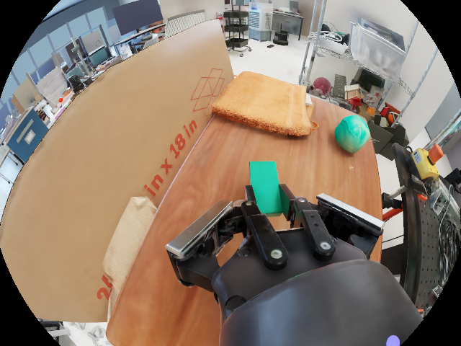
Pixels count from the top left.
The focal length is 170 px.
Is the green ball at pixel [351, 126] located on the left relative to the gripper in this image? No.
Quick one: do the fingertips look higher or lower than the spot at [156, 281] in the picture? Higher.
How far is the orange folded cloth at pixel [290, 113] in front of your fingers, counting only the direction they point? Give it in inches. 5.2
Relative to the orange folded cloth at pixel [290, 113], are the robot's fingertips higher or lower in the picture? Lower.
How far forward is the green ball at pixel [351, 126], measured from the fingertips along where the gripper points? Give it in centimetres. 7.5
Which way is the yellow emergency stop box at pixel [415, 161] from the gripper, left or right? right
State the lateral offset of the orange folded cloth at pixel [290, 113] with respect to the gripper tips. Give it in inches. right 2.7
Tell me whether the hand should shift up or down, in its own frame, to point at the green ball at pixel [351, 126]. up
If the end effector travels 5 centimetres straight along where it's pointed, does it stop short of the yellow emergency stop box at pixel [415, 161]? Yes.
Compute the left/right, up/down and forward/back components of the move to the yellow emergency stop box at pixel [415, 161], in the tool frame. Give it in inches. right 16.5, then up 1.1, then forward 3.0
